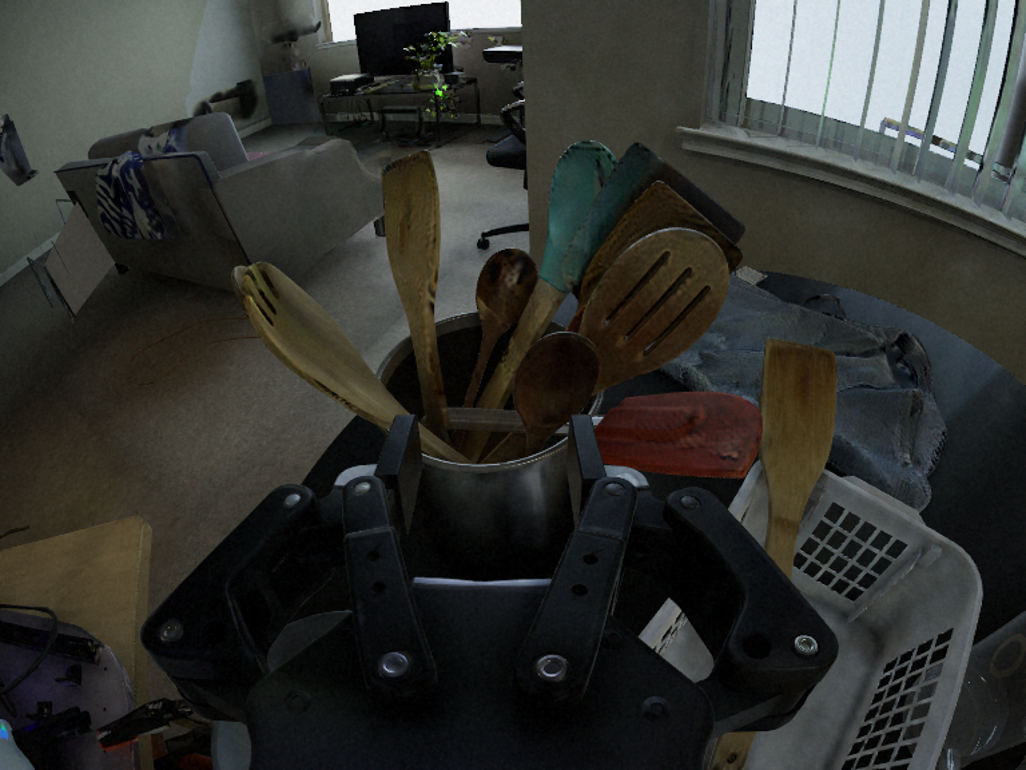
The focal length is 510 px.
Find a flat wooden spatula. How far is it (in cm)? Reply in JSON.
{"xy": [410, 213], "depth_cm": 31.6}
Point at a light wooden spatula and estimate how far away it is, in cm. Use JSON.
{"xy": [807, 399], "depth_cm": 30.3}
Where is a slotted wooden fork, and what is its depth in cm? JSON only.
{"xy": [289, 308], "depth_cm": 22.5}
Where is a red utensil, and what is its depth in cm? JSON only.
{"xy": [698, 435], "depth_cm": 20.9}
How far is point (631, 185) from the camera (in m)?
0.27
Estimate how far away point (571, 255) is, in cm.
29.7
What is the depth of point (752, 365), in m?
0.52
